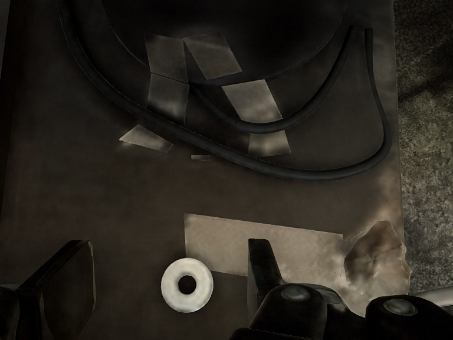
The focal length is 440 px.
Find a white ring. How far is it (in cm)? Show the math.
Pixel: (200, 273)
Edge pixels: (187, 258), (187, 312)
Apparent span = 312 - 258 = 54 px
Physical span ≈ 2.0 cm
Depth = focal length * physical span / apparent span = 440 * 2.0 / 54 = 16.3 cm
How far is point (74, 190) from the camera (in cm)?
17.7
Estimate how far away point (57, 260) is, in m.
0.113
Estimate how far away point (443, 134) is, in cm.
96.4
